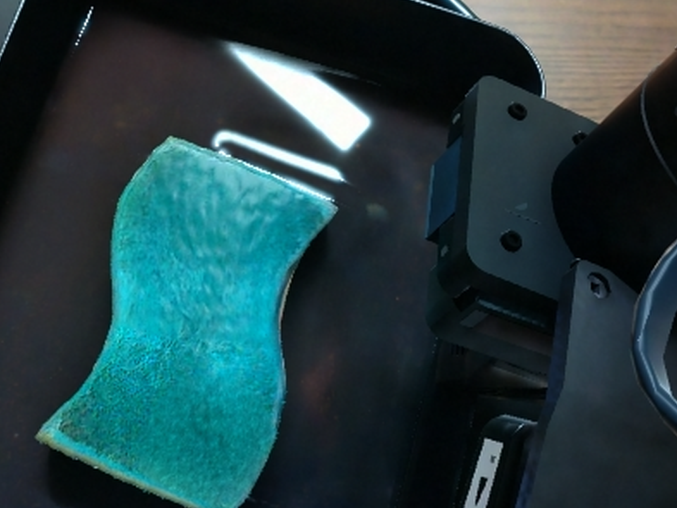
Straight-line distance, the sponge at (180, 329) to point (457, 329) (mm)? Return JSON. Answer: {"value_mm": 106}
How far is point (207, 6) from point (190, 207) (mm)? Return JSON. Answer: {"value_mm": 95}
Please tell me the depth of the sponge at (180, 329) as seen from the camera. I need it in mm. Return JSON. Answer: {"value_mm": 259}
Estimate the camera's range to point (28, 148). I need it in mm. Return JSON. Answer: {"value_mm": 293}
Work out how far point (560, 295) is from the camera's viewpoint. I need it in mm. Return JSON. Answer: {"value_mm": 181}
